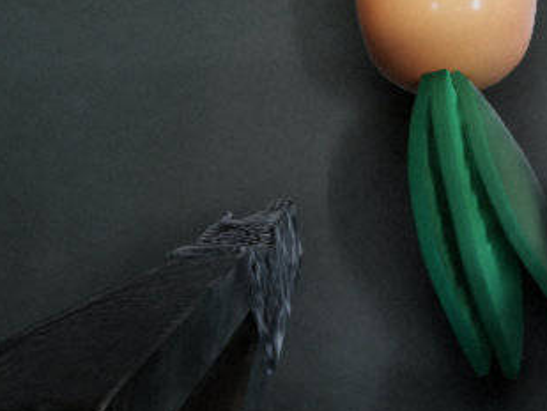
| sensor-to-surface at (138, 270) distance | 18.0cm. |
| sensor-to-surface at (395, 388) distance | 15.8cm. |
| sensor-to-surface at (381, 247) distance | 16.9cm. |
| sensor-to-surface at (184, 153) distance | 18.8cm. |
